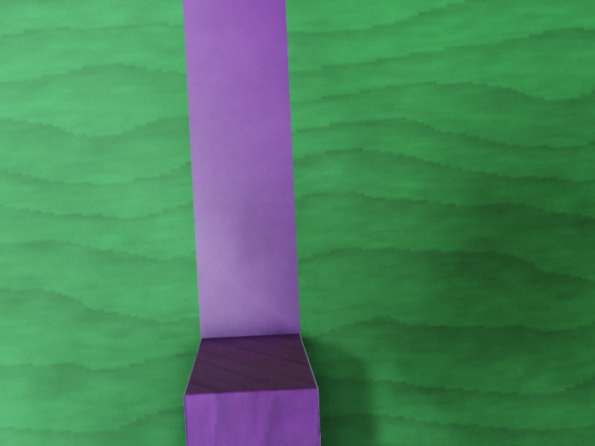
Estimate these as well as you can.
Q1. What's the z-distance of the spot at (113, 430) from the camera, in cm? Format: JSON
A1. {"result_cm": 9.7}

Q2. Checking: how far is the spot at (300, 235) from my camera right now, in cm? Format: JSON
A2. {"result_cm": 9.7}

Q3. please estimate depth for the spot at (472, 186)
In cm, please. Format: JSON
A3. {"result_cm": 9.9}

